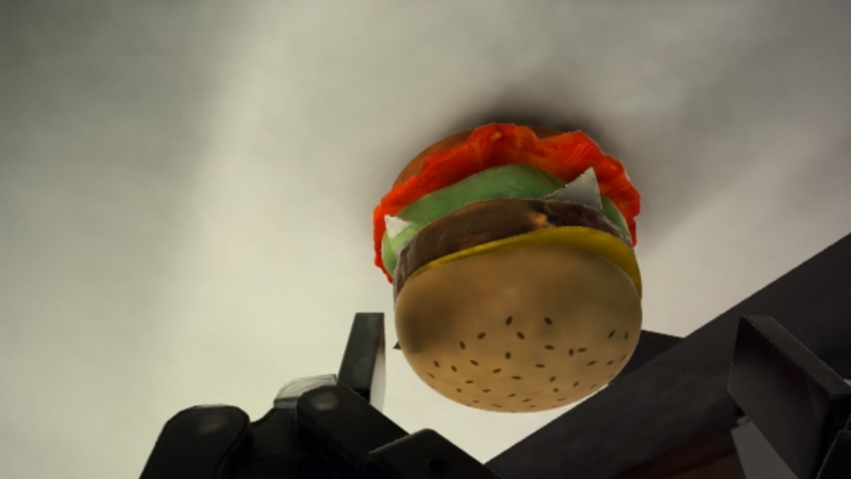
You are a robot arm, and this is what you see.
Left of the end effector or right of it, where's the point at (262, 69)?
Answer:
left
Left of the end effector or right of it, where's the point at (16, 132)?
Answer:
left
Left of the end effector or right of it, where's the point at (152, 371)?
Answer:
left
What is the depth gap between the gripper fingertips and the point at (152, 371), along the approach direction only?
Answer:
4 in
What vertical correction in the tool frame aligns the tool tip with the point at (152, 371)?
Answer:
3 in down
